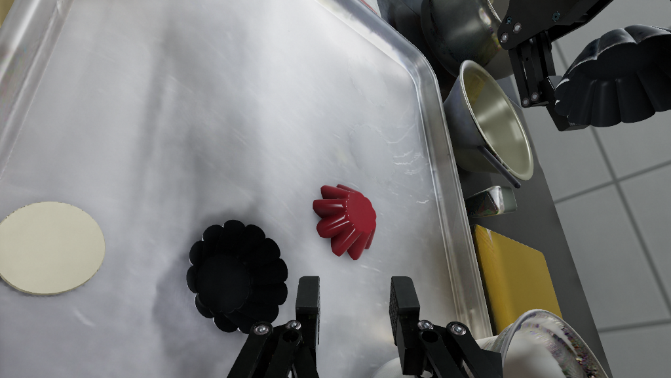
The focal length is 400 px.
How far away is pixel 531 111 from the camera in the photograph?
0.876 metres

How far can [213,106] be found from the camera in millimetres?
286

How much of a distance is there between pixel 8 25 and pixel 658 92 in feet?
1.056

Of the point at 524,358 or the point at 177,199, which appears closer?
the point at 177,199

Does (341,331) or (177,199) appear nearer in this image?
(177,199)

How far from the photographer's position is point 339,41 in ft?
1.456

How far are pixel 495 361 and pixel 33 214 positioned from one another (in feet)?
0.665

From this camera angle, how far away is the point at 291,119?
1.111 ft

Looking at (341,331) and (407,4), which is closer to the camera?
(341,331)

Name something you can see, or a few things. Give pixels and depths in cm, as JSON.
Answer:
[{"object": "small block", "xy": [483, 208], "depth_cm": 48.4}, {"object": "dark utensil", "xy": [512, 182], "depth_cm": 33.5}, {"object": "round cream dough wrapper", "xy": [35, 247], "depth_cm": 18.1}, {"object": "black flower mold", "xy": [586, 92], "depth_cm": 22.0}]

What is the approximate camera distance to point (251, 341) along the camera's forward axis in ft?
0.410

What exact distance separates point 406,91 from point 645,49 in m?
0.327

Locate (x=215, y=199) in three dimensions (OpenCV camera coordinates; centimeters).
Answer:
(-7.7, 0.7, 25.8)

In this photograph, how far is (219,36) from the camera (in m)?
0.317

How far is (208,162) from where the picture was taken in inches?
10.42

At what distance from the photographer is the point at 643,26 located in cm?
17.8

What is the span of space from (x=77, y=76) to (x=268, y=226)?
0.144 metres

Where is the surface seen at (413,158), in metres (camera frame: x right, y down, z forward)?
(0.090, -0.035, 0.459)
